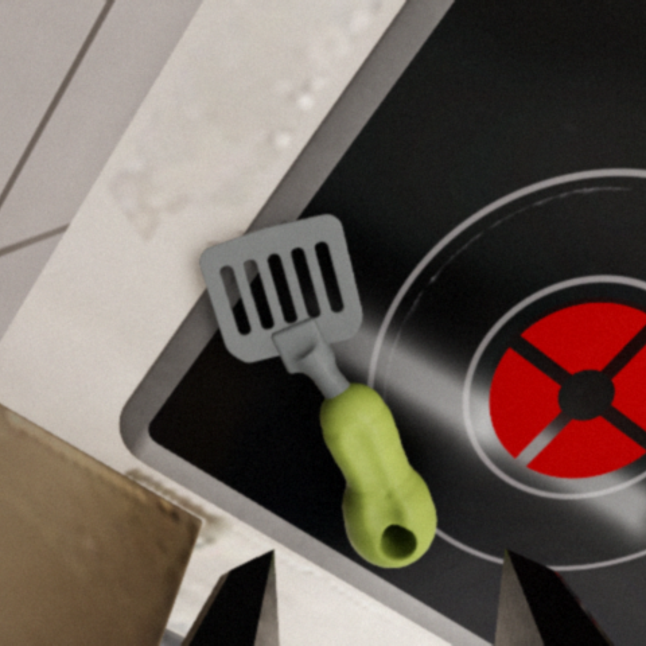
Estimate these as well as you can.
(1) By how much should the gripper move forward to bring its tips level with the spatula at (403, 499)?
A: 1.5 cm B: 2.7 cm
Solution: B
(2) By how much should the gripper move forward to bring its tips level with the point at (629, 439)?
A: 4.7 cm B: 3.0 cm
Solution: A
(3) By how much should the gripper move forward to bring its tips level with the point at (425, 19)?
A: 16.4 cm B: 31.3 cm C: 8.6 cm D: 4.5 cm
Solution: D
(4) how far left-right is the spatula relative to the hand
Solution: right 0.5 cm
